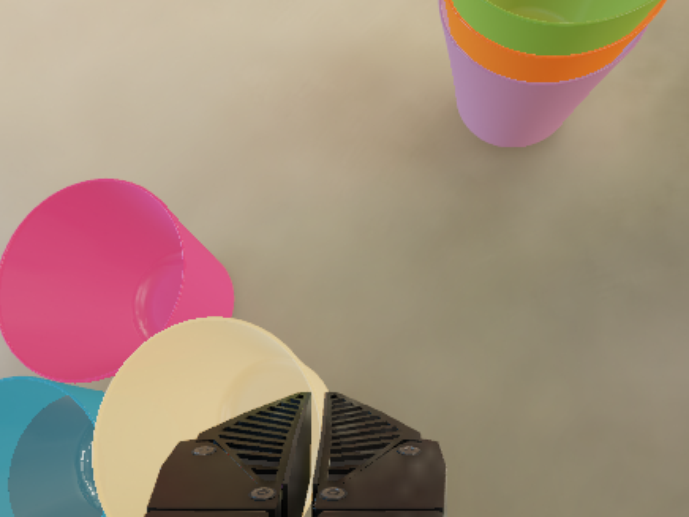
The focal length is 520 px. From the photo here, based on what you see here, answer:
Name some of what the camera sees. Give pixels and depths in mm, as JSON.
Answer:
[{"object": "purple cup", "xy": [478, 98], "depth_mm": 220}, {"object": "bright pink cup", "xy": [117, 253], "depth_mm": 257}]

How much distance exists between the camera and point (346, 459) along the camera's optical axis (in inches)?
4.82

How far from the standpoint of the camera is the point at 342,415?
15.0cm

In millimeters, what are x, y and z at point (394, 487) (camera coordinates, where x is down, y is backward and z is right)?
(46, -106, 10)

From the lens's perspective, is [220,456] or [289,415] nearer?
[220,456]

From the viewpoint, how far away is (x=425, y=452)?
0.408 ft

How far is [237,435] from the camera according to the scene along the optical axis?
0.442 ft

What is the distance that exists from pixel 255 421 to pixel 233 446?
0.61 inches

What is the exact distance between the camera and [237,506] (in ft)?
0.324

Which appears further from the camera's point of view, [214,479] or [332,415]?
[332,415]

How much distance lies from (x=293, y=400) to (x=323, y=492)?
0.063 m

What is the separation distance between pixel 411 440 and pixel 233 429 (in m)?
0.047

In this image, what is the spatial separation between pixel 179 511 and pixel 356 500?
0.032 metres

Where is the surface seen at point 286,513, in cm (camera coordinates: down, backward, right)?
(5.2, -10.8, -1.2)

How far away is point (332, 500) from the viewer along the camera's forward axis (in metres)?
0.101

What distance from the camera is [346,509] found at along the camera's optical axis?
0.323 feet

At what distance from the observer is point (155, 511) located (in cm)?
9.7
